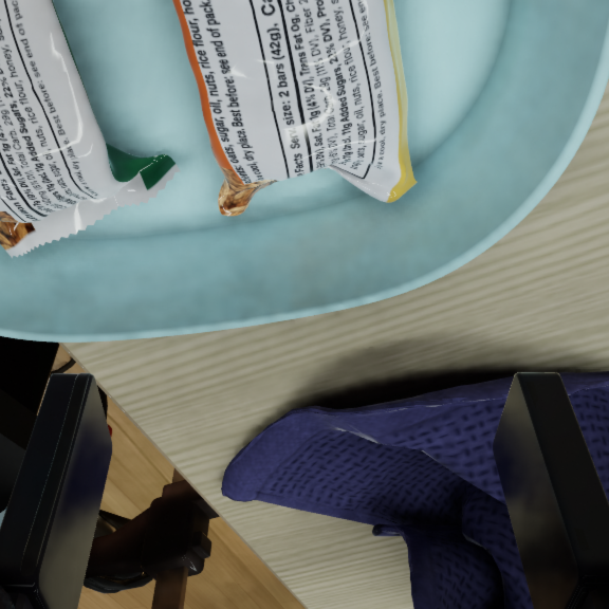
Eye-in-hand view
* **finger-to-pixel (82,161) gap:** 7 cm
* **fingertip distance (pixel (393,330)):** 10 cm
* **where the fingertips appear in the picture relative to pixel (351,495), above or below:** above
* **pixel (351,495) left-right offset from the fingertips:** 2 cm to the right
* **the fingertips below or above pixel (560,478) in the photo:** above
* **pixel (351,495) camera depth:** 28 cm
